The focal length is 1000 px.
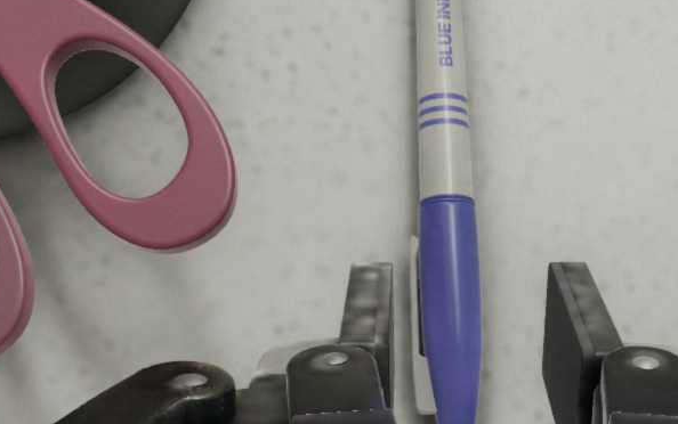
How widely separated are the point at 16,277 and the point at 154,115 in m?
0.073

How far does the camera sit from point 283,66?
241 millimetres

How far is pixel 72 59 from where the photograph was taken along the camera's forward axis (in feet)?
0.722

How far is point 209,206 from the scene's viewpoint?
0.177 metres

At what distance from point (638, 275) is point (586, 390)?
3.47 inches

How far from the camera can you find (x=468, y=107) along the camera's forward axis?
23.5 cm

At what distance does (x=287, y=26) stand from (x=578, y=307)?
11.8 centimetres

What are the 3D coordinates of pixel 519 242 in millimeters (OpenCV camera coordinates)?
(41, 7, 227)

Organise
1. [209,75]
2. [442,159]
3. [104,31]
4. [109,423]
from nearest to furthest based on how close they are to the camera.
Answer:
[109,423]
[104,31]
[442,159]
[209,75]

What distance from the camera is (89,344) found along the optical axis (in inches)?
9.00

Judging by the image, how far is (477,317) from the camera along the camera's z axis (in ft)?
0.692

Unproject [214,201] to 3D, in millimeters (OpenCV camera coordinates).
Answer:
(-22, -2, 178)

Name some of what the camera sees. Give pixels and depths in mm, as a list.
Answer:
- pen (441, 128): 221 mm

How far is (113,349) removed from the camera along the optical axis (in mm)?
228

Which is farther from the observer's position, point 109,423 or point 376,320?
point 376,320

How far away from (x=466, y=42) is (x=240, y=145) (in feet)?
0.193

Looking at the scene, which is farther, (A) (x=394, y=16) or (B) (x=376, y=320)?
(A) (x=394, y=16)

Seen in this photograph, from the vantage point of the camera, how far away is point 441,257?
212 mm
